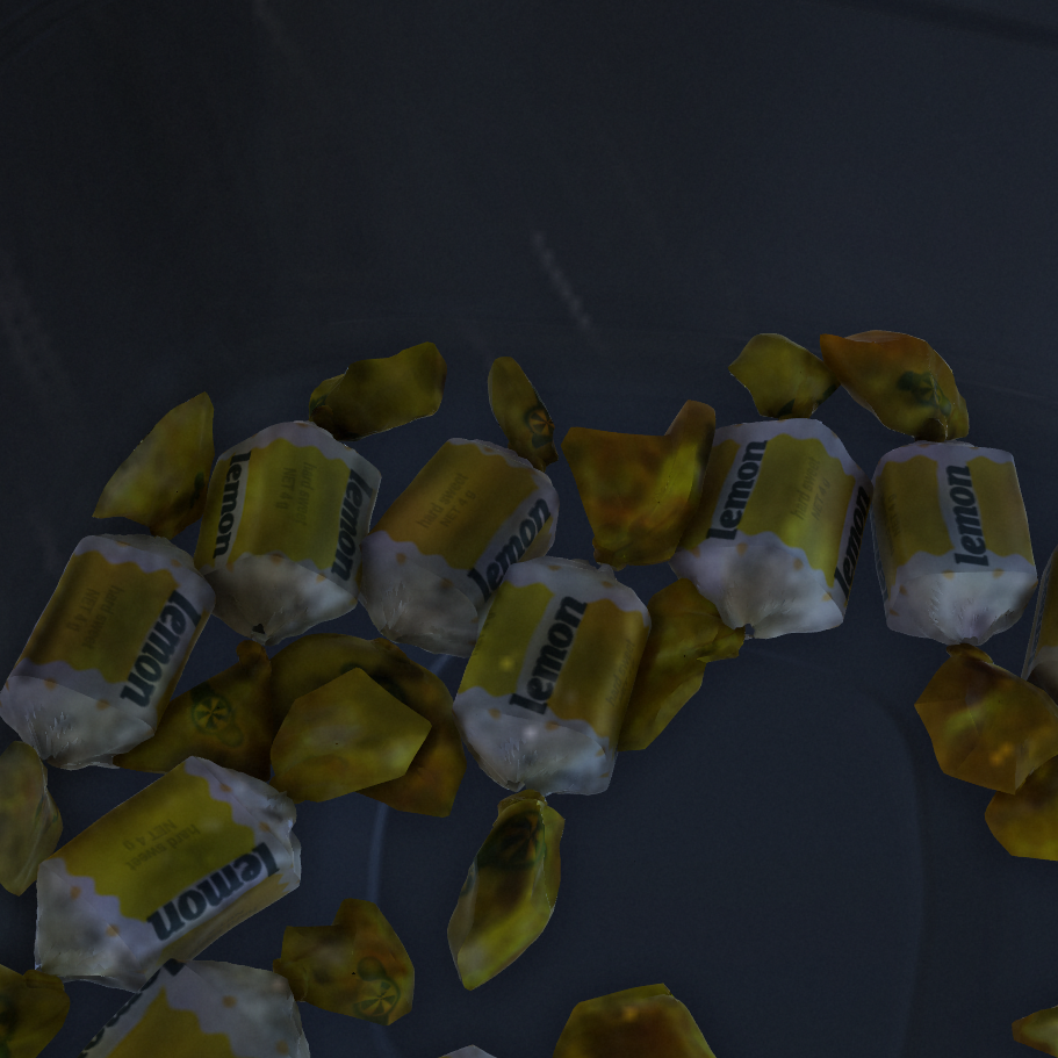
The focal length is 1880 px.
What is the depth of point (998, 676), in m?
0.185
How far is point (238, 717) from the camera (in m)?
0.177
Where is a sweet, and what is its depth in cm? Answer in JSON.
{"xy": [71, 666], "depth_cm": 17.1}
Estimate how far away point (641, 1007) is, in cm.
16.8
